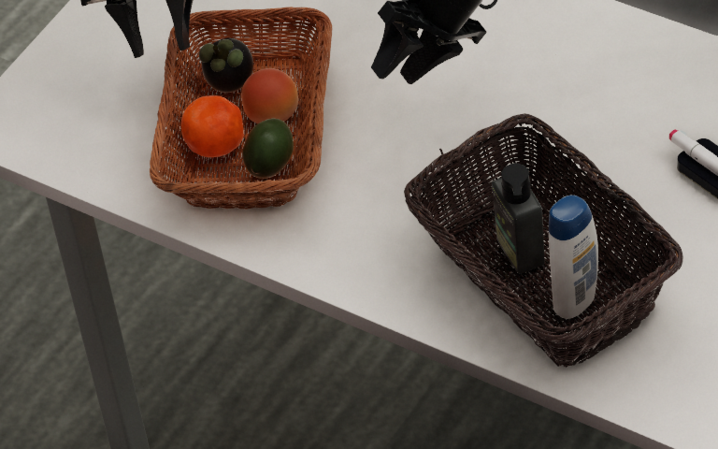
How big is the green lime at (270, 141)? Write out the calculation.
Physical span ≈ 7.2 cm
Edge pixels: (254, 175), (281, 120)
Span in the image = √((281 − 254)² + (175 − 120)²) = 61 px
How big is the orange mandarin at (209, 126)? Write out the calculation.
Physical span ≈ 7.3 cm
Edge pixels: (181, 129), (242, 124)
Span in the image = √((242 − 181)² + (129 − 124)²) = 61 px
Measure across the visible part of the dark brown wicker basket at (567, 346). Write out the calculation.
Physical span ≈ 29.0 cm
Edge pixels: (458, 146), (639, 325)
Span in the image = √((639 − 458)² + (325 − 146)²) = 255 px
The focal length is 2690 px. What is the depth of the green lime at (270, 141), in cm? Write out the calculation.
Depth = focal length × physical span ÷ span in the image = 2690 × 7.2 ÷ 61 = 317.5 cm
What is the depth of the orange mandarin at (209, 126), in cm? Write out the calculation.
Depth = focal length × physical span ÷ span in the image = 2690 × 7.3 ÷ 61 = 321.9 cm
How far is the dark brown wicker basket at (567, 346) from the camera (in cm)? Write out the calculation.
Depth = focal length × physical span ÷ span in the image = 2690 × 29.0 ÷ 255 = 305.9 cm
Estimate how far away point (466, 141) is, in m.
3.062
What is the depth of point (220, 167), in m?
3.207
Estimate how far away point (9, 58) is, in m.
4.430
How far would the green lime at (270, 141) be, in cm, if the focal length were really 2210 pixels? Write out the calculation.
Depth = focal length × physical span ÷ span in the image = 2210 × 7.2 ÷ 61 = 260.9 cm
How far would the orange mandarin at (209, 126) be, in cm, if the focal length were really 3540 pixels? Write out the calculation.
Depth = focal length × physical span ÷ span in the image = 3540 × 7.3 ÷ 61 = 423.6 cm
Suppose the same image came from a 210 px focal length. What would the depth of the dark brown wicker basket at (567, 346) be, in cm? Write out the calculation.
Depth = focal length × physical span ÷ span in the image = 210 × 29.0 ÷ 255 = 23.9 cm
